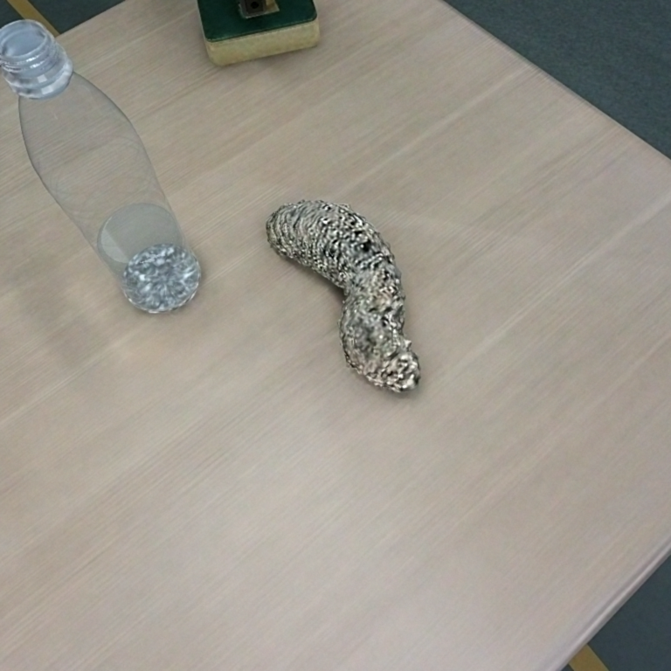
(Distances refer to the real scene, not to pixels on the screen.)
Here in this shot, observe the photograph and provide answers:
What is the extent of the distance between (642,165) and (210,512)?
443 millimetres

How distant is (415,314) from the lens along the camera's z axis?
0.451 m

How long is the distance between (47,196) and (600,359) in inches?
18.46

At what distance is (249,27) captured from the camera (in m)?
0.550

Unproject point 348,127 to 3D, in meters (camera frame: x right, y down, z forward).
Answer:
(0.011, -0.186, 0.533)

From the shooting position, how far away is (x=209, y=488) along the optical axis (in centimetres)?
40.1

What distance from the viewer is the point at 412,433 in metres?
0.412

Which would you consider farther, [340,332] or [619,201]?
[619,201]

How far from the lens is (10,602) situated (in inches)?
14.81

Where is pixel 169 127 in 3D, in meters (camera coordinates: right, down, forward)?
(-0.152, -0.189, 0.542)

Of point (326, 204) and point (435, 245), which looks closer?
point (326, 204)

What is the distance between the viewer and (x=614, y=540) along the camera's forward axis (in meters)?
0.377

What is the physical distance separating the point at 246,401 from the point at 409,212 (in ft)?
0.670

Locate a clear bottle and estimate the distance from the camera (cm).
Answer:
(93,171), 31.6 cm

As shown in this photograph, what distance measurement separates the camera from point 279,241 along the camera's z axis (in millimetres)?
454

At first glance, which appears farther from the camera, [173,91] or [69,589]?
[173,91]

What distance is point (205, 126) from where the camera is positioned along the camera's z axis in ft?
1.776

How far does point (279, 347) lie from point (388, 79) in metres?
0.287
